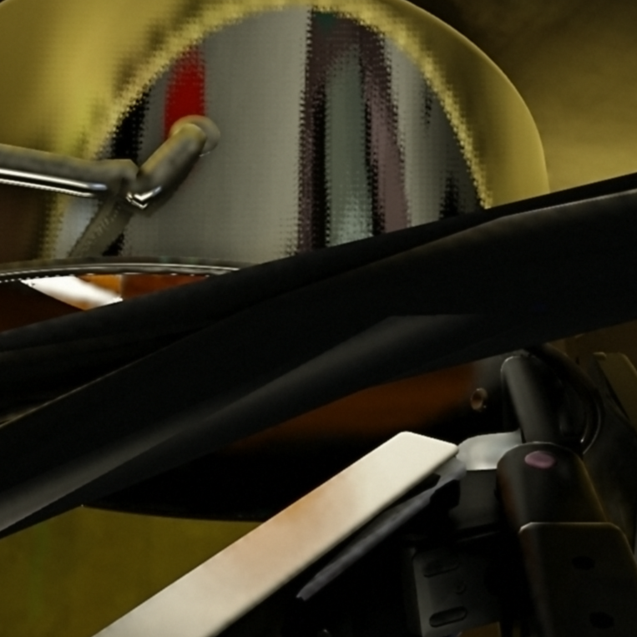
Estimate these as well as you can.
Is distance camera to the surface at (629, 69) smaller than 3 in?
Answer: No.
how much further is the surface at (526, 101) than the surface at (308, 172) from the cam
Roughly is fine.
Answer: 3 in.
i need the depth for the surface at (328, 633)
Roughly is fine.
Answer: 4 in.
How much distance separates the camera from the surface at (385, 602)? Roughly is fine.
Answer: 4 in.
